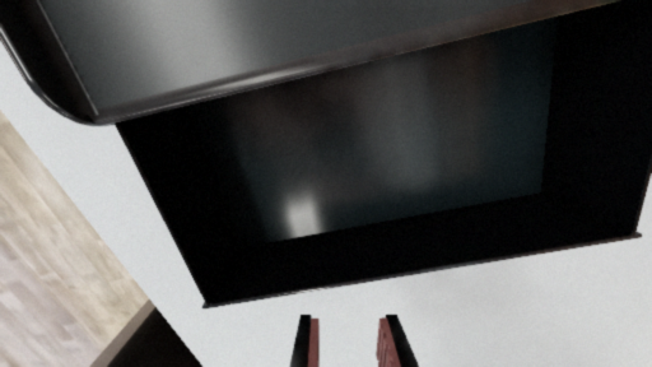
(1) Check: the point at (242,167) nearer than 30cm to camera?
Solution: Yes.
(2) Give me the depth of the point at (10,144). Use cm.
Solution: 94cm.
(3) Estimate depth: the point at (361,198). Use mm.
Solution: 178mm.
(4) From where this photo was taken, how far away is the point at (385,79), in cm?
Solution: 15cm.
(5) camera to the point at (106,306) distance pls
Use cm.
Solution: 123cm.
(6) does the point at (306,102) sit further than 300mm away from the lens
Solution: No.
